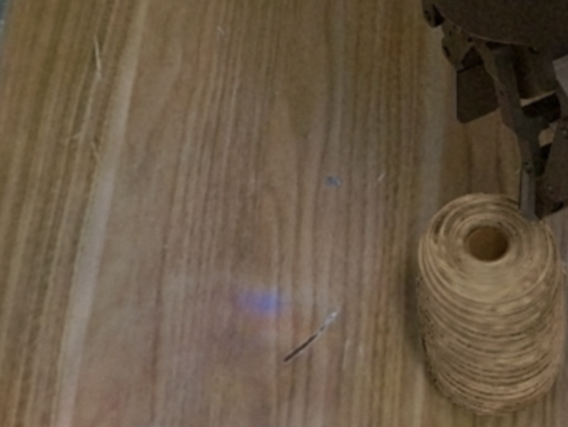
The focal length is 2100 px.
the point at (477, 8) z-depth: 0.812 meters
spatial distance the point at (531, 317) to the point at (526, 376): 0.042 meters
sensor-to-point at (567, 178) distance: 0.855 meters
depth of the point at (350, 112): 1.153 meters
